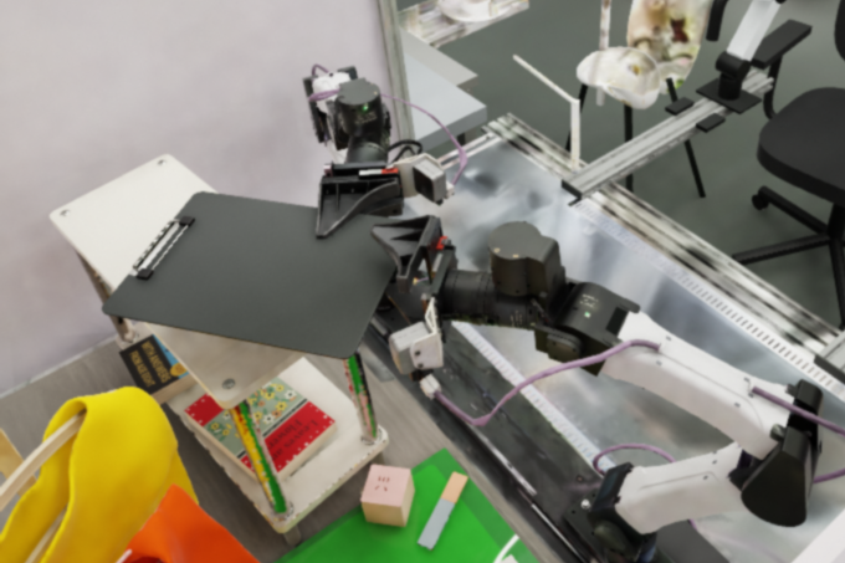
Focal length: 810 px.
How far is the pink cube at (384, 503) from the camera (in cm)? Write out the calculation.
Actual span ≈ 7.9 cm
Endpoints: (382, 524), (390, 466)
Apparent span = √((390 - 382)² + (524 - 466)²) = 59 px
Depth = focal length × actual span / apparent span = 810 × 7.9 / 59 = 108.5 cm
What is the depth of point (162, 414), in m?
0.909
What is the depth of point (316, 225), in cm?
100.9
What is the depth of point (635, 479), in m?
0.994
